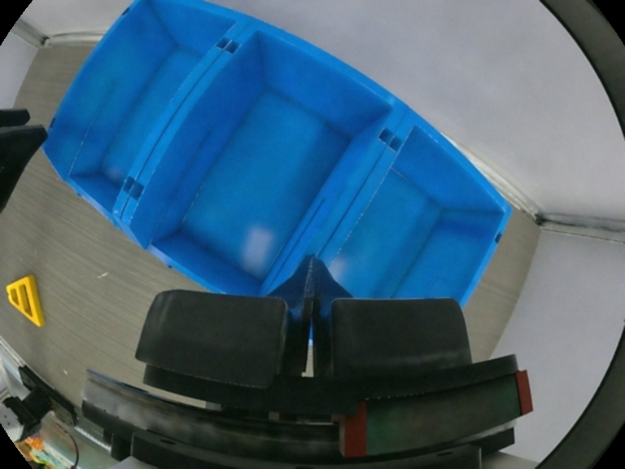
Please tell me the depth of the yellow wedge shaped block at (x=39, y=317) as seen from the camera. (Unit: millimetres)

The range from the camera to the yellow wedge shaped block at (x=39, y=317) is 244mm.

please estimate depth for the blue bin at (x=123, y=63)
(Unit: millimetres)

The z-distance from the camera to the blue bin at (x=123, y=63) is 179mm.

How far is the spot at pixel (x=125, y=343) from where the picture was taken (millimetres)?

The camera's distance to the spot at pixel (x=125, y=343) comes out to 281mm.

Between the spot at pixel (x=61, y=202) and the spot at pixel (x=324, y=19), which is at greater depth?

Of the spot at pixel (x=61, y=202) and the spot at pixel (x=324, y=19), the one farther from the camera is the spot at pixel (x=61, y=202).

